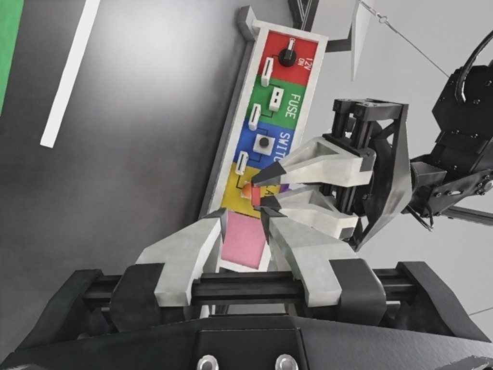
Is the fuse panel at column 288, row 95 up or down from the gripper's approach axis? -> Up
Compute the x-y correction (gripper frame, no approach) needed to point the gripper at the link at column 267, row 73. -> 37mm to the right and 104mm up
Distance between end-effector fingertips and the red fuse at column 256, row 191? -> Roughly 27mm
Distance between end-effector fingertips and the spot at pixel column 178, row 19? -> Roughly 270mm
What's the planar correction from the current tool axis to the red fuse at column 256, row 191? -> 10mm to the right and 11mm up
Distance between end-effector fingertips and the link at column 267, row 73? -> Roughly 272mm
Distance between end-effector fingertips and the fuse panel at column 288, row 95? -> Roughly 277mm
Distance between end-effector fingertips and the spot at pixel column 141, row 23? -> Roughly 240mm
